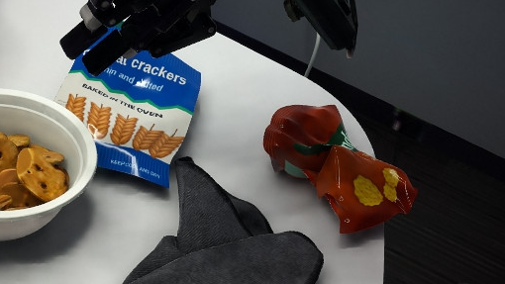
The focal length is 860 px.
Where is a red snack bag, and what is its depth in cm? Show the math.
Pixel: (312, 141)
Edges: (276, 110), (388, 219)
Span in pixels = √((388 − 276)² + (219 − 110)²) = 156 px
Actual span ≈ 14.6 cm
Depth = focal length × actual span ÷ span in pixels = 860 × 14.6 ÷ 156 = 80.5 cm
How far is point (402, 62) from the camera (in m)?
2.11
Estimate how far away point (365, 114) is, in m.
2.23
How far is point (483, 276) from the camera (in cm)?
184.2
